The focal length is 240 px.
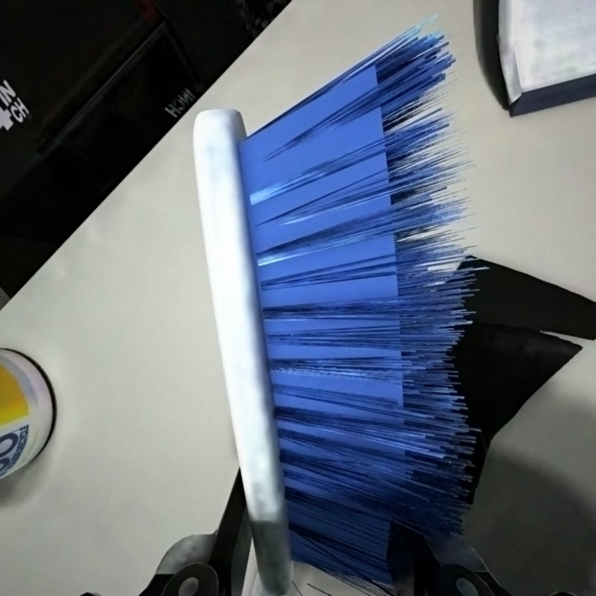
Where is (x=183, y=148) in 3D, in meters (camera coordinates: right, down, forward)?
(-0.096, -0.125, 0.203)

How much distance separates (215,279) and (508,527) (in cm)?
28.3

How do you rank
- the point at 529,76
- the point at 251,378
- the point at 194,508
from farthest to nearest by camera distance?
the point at 194,508 → the point at 529,76 → the point at 251,378

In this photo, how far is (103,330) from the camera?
20.9 cm

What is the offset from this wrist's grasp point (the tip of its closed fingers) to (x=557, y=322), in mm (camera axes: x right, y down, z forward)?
(183, -56, 77)

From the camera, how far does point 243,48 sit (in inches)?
42.18

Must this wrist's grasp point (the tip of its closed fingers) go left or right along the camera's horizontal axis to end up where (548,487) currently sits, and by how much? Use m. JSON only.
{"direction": "right", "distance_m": 0.182}

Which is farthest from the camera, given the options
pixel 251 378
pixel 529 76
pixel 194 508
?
pixel 194 508

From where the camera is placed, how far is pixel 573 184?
7.04 inches

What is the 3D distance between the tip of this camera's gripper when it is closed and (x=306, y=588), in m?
0.189

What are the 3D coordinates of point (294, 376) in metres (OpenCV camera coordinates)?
(-0.001, 0.023, 0.070)

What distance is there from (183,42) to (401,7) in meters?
1.430

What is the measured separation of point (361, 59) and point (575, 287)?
0.238 meters

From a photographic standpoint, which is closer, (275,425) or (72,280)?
(275,425)

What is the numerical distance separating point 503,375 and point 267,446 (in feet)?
0.611

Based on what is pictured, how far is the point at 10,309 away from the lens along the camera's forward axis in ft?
0.709

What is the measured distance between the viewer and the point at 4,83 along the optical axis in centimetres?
62.2

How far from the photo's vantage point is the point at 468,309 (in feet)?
0.583

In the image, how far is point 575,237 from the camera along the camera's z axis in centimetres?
17.9

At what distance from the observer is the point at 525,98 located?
6.78 inches

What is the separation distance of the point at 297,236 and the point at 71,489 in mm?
310

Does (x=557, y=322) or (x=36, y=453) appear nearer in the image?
(x=557, y=322)

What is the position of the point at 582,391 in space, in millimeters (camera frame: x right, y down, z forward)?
(211, 70, 179)

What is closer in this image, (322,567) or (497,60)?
(322,567)

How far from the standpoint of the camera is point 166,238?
204 mm

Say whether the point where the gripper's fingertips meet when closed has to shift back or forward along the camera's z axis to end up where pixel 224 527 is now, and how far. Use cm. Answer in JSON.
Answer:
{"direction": "back", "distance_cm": 3.1}

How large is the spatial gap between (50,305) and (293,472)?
26.1 centimetres
